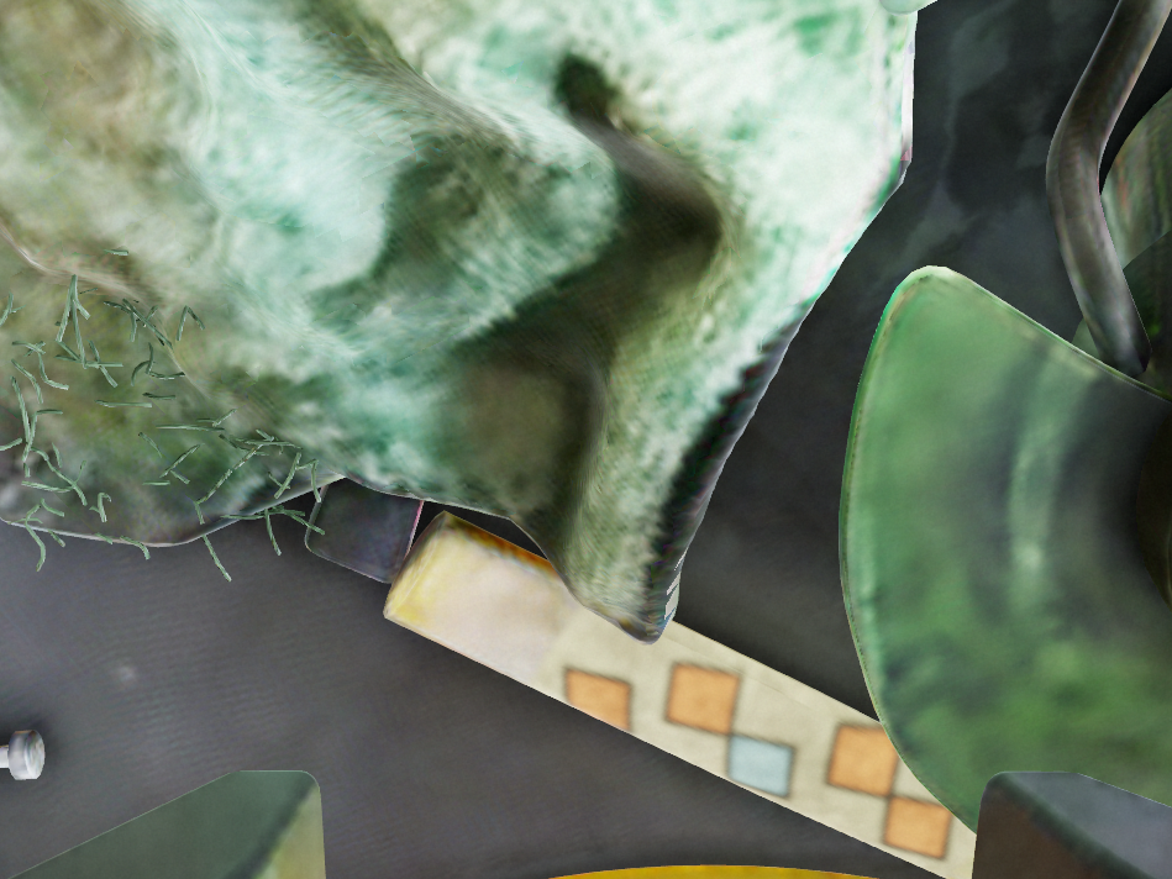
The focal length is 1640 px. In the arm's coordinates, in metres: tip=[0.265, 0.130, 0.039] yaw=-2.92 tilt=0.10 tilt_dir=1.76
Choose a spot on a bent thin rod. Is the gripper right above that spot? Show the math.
Bent thin rod: pixel (1120, 56)
Spot straight below the gripper: (594, 208)
Error right in the picture: about 0.055 m
Error up in the picture: about 0.010 m
Picture right, in the arm's axes = (cos(yaw), sin(yaw)) = (cos(-2.92), sin(-2.92)) = (-0.976, -0.220)
Picture up, in the arm's axes = (-sin(yaw), cos(yaw)) = (0.220, -0.976)
Move = error right * picture right + error up * picture up = 0.055 * (-0.976, -0.220) + 0.010 * (0.220, -0.976) = (-0.051, -0.022) m
Target = tip + move = (0.265, 0.130) + (-0.051, -0.022) = (0.214, 0.108) m
Length of the move = sqrt((-0.051)^2 + (-0.022)^2) = 0.056 m
Lined up (within 0.02 m)? 0.056 >= 0.02, so no
